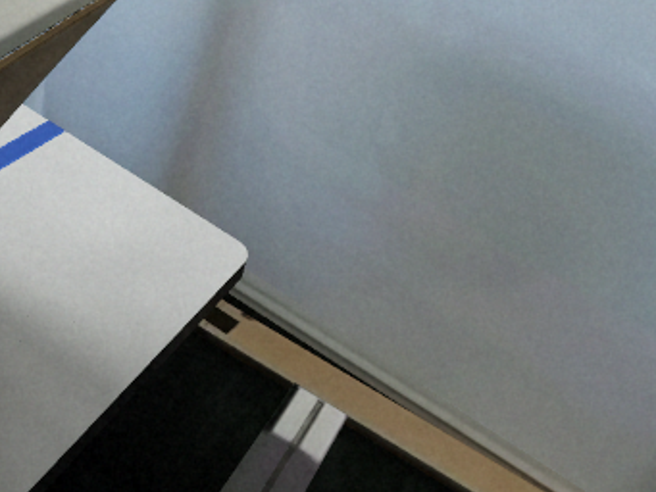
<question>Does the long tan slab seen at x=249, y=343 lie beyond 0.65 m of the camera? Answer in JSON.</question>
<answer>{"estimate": true}</answer>
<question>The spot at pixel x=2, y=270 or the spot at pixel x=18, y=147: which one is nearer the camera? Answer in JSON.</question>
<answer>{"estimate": "spot at pixel x=2, y=270"}</answer>
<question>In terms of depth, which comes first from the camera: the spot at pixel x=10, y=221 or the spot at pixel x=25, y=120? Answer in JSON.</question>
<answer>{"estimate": "spot at pixel x=10, y=221"}</answer>
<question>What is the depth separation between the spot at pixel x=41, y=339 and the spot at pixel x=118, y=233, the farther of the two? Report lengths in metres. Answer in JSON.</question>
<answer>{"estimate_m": 0.109}</answer>
